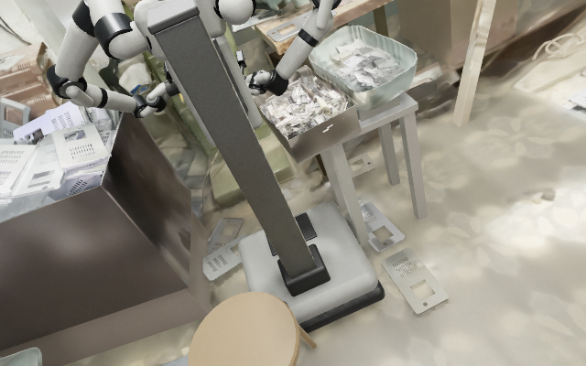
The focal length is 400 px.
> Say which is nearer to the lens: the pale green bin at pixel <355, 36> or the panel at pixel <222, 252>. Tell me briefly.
Going with the pale green bin.
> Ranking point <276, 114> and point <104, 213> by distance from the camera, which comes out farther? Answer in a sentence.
The farther one is point <276, 114>.
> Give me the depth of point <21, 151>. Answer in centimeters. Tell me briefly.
About 141 cm from the camera.
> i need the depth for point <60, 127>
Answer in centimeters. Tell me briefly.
Roughly 150 cm from the viewpoint.
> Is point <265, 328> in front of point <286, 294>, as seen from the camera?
Yes.
